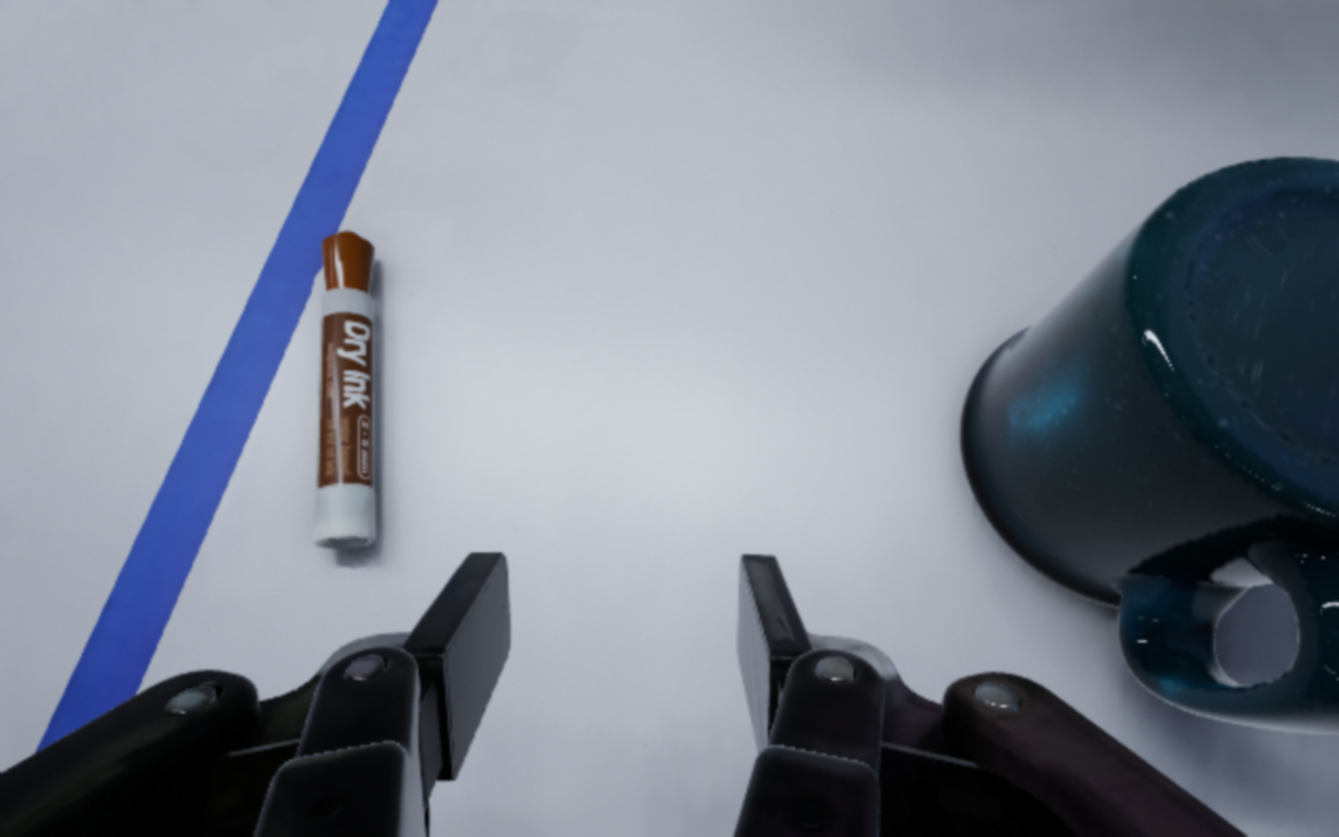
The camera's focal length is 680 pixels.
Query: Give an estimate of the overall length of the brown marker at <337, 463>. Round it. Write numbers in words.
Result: four inches
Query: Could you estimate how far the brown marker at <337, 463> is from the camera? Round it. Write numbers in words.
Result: nine inches
